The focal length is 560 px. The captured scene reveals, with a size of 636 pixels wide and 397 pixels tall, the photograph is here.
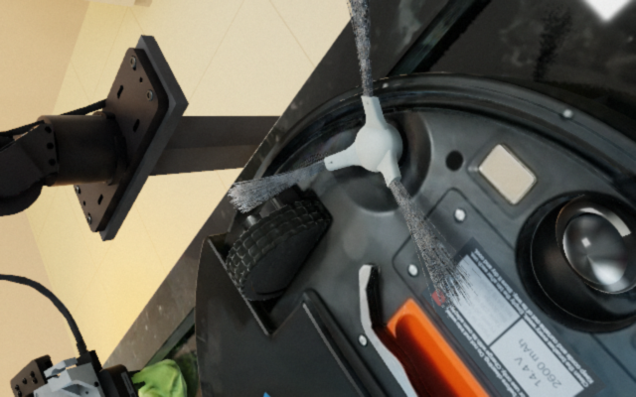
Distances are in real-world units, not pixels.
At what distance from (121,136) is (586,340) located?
0.42 meters

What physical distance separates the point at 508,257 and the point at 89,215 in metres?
0.47

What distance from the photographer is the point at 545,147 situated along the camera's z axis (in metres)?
0.21

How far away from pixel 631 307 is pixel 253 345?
212 millimetres

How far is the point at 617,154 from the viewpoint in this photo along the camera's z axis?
19.3cm

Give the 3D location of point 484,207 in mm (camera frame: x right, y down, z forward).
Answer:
(67, 4, 225)

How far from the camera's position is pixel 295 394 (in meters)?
0.32

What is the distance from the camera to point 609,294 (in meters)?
0.20

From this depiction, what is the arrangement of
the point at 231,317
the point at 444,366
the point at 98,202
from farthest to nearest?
the point at 98,202 > the point at 231,317 > the point at 444,366

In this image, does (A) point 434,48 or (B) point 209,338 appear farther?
(B) point 209,338

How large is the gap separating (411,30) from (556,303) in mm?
163

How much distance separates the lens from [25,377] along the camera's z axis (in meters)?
0.50

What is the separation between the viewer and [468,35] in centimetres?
29.8

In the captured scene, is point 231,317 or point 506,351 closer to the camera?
point 506,351

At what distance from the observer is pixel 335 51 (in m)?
0.34

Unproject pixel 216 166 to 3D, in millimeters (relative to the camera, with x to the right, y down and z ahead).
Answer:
(-111, -35, 612)

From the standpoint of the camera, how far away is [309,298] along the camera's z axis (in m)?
0.31
